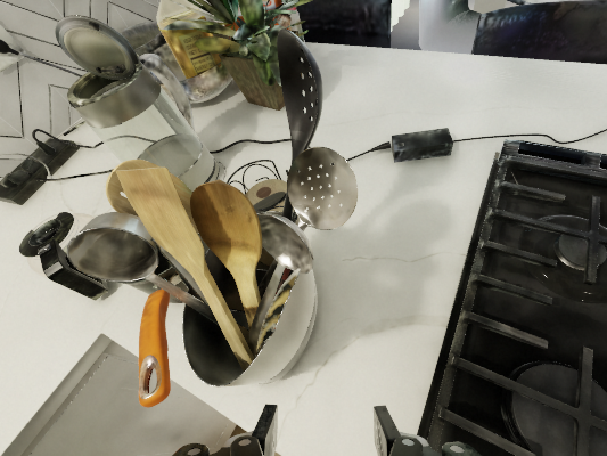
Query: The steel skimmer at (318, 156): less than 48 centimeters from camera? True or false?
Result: true
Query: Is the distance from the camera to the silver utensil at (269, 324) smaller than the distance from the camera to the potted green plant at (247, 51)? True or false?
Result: true
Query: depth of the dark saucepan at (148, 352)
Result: approx. 32.0 centimeters
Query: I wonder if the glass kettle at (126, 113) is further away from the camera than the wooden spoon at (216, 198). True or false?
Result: true
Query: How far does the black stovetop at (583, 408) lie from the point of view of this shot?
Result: approx. 29.2 centimeters
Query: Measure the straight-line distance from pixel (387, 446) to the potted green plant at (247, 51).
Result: approx. 74.6 centimeters
